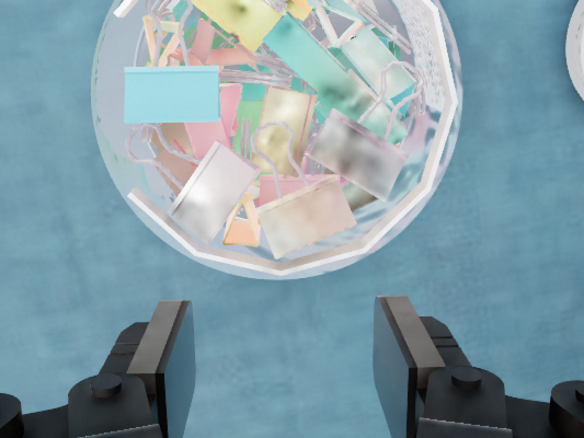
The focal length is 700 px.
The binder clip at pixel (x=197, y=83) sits 188 mm from the camera.
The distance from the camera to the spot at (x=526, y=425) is 111 mm.
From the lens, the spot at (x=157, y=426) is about 93 mm away.
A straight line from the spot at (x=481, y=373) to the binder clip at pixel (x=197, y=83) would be 112 mm long.
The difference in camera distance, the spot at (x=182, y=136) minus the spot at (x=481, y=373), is 119 mm.
